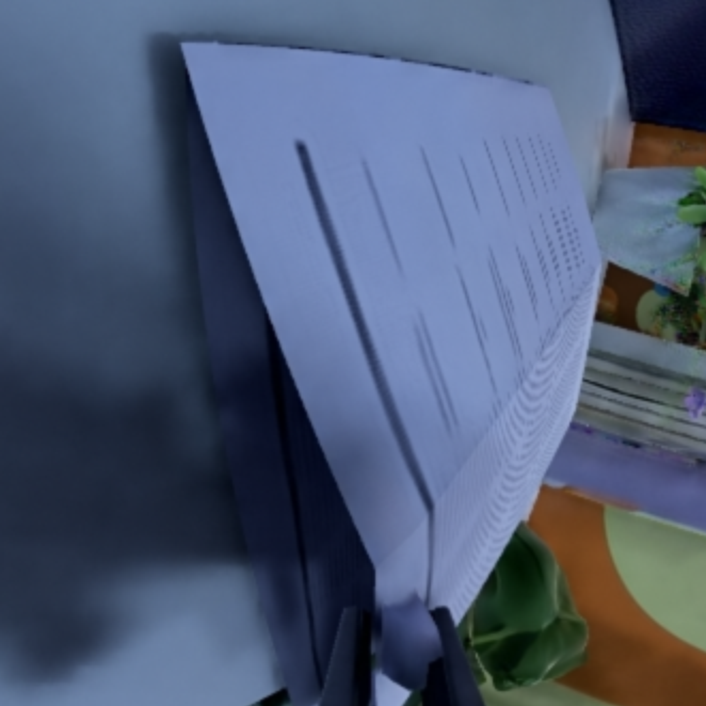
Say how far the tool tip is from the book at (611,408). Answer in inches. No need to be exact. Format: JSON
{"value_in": 14}
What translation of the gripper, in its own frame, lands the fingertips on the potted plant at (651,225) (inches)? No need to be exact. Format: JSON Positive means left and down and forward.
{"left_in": -8, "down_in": -6, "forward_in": 10}
